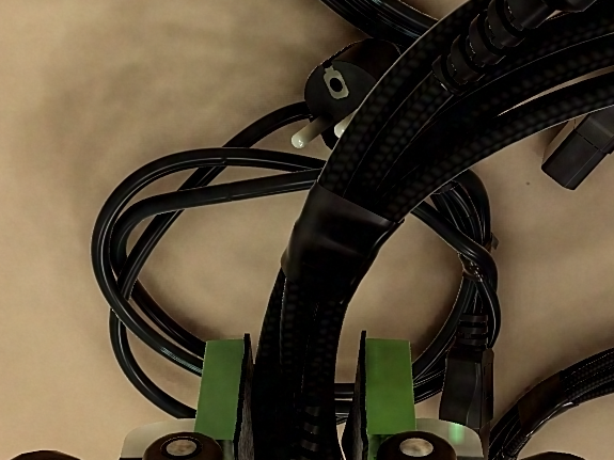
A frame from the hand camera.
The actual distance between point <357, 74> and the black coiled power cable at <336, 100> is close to 14 mm.
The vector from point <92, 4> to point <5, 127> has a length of 60 mm.
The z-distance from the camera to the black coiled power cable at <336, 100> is 344 mm.
